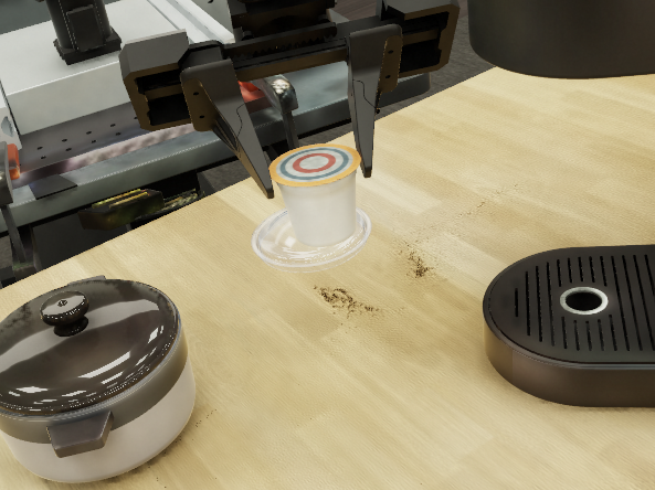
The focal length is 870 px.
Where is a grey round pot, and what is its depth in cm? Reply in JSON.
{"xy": [169, 407], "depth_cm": 49.6}
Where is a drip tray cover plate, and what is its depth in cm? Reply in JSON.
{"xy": [517, 273], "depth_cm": 54.0}
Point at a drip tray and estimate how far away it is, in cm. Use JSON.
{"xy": [644, 382], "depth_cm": 46.1}
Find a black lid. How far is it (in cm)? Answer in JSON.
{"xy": [108, 322], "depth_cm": 49.9}
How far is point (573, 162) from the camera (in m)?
0.698
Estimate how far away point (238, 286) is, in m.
0.640
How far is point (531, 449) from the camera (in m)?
0.464
